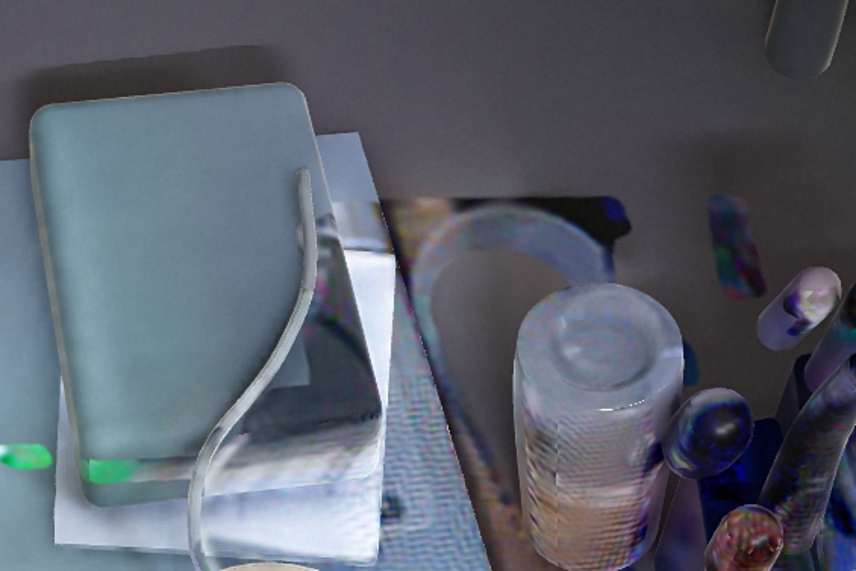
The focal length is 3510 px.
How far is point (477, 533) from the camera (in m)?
1.073
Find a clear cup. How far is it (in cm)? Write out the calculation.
Pixel: (579, 396)
Edges: (515, 426), (666, 426)
Size in pixels = 666 - 515 = 151 px
Physical size ≈ 4.5 cm
Depth = focal length * physical size / size in pixels = 3510 * 4.5 / 151 = 104.6 cm
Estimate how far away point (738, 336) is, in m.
1.136
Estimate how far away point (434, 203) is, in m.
1.158
